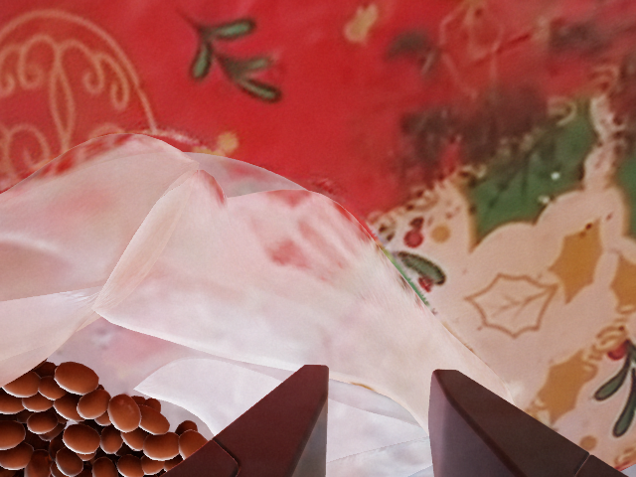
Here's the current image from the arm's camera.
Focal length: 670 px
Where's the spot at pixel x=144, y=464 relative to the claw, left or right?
Left
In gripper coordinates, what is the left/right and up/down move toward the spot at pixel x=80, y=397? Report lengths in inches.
Left 2.8 in and down 1.2 in
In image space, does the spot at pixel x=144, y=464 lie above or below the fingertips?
Below
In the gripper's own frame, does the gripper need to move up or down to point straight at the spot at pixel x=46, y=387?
Down
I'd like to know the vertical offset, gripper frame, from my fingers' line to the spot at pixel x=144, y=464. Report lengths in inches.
Down 1.9 in
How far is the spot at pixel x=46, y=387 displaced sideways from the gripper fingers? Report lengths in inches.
Left 3.1 in
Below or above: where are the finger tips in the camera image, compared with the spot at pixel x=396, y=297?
Below
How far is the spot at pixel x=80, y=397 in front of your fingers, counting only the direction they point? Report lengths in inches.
2.0 in
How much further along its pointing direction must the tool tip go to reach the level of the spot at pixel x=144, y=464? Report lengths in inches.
2.0 in
